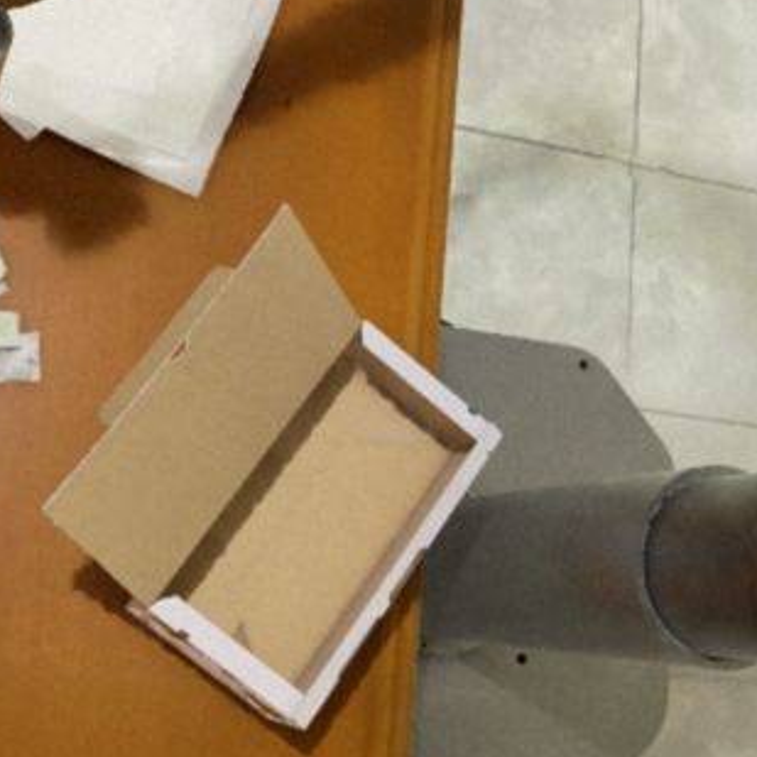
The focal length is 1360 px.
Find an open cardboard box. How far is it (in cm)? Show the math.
Pixel: (307, 439)
Endpoints: (154, 631), (384, 333)
Apparent span = sqrt((384 - 154)**2 + (631 - 333)**2) = 376 px
True span ~ 28.4 cm
Depth = focal length * true span / apparent span = 1360 * 28.4 / 376 = 102.7 cm
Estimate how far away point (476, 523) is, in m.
1.33
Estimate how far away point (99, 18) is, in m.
1.12
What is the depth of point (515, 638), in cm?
128.2
